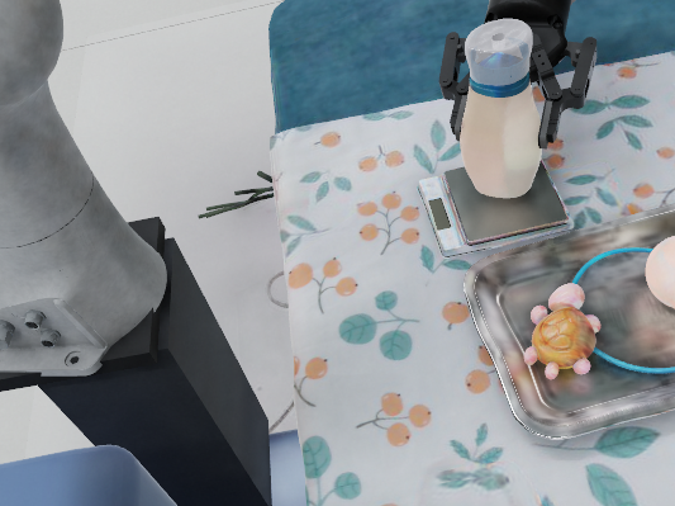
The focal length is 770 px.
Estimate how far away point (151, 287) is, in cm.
73.7
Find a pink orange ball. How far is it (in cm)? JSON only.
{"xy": [670, 279], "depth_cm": 62.0}
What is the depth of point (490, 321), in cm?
66.9
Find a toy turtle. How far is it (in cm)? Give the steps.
Position in the image: (571, 335)
Edges: (556, 376), (571, 282)
Apparent size = √((571 − 556)² + (376 − 282)²) = 95 px
Real size ≈ 8.1 cm
Depth = focal length × real size / apparent size = 770 × 8.1 / 95 = 65.7 cm
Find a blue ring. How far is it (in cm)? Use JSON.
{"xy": [631, 368], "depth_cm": 62.7}
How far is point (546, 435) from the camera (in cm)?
58.9
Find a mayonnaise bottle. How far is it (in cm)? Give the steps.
Position in the image: (510, 161)
Edges: (459, 137), (538, 134)
Apparent size = √((538 − 459)² + (137 − 134)²) = 79 px
Real size ≈ 6.8 cm
Depth = focal length × real size / apparent size = 770 × 6.8 / 79 = 66.3 cm
